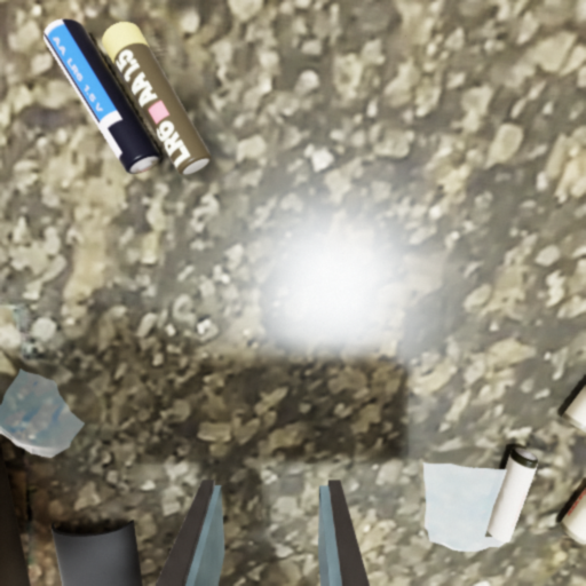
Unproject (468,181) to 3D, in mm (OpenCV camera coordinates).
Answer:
(70, -45, 130)

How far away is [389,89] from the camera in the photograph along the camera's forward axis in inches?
4.85

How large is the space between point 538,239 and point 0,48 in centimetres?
22.0

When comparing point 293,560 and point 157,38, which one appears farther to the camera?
point 293,560

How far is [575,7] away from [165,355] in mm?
208

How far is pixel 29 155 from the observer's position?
126 mm

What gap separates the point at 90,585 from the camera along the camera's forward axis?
6.04 inches

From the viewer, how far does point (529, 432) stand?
151 mm

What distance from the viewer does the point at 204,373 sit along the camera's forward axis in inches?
5.65

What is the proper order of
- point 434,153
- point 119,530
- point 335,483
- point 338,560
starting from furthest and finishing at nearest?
point 119,530 → point 434,153 → point 335,483 → point 338,560

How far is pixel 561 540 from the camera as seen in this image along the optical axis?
16.2 centimetres

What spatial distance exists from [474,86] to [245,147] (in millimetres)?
90

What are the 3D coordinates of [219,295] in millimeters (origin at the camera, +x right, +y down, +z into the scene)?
(-31, 1, 137)

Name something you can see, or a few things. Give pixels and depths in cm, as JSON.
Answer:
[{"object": "brown battery", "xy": [192, 152], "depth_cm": 11.4}, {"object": "pale blue wrap", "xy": [461, 513], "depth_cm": 14.7}, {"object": "small translucent sheet", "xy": [28, 405], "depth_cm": 13.5}]

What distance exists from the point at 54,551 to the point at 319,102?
0.788 feet

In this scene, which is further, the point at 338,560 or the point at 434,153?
the point at 434,153

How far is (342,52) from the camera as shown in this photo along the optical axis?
0.121 m

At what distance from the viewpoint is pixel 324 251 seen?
134mm
